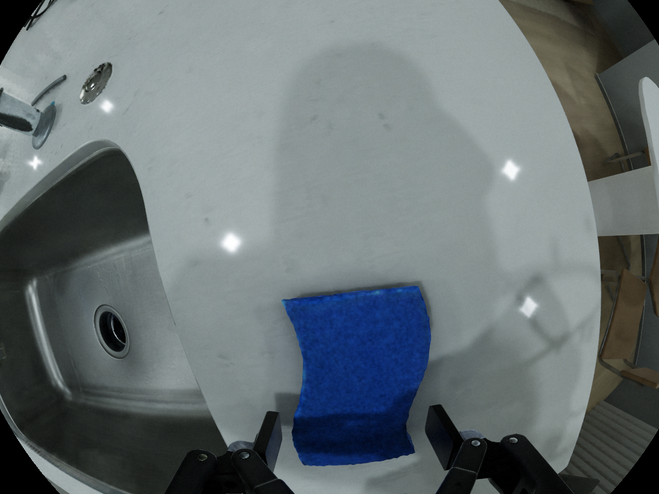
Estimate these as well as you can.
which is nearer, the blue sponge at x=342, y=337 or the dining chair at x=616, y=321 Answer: The blue sponge.
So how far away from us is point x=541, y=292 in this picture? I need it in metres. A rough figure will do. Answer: 0.14 m.
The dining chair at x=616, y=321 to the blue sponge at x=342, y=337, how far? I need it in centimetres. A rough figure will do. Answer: 146 cm.
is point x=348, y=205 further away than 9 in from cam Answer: No.
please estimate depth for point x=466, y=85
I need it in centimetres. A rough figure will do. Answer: 14 cm.
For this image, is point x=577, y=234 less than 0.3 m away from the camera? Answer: Yes.
